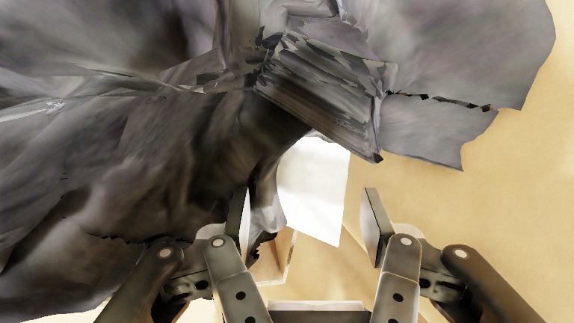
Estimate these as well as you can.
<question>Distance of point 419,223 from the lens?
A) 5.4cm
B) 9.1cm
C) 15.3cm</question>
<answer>C</answer>
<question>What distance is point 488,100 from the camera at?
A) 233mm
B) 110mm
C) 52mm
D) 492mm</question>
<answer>B</answer>
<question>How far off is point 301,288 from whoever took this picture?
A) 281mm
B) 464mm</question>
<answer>A</answer>
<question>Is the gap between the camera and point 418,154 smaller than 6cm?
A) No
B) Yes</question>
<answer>A</answer>
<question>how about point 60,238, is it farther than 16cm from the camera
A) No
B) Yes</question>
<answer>A</answer>
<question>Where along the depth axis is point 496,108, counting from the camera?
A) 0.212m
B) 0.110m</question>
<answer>B</answer>
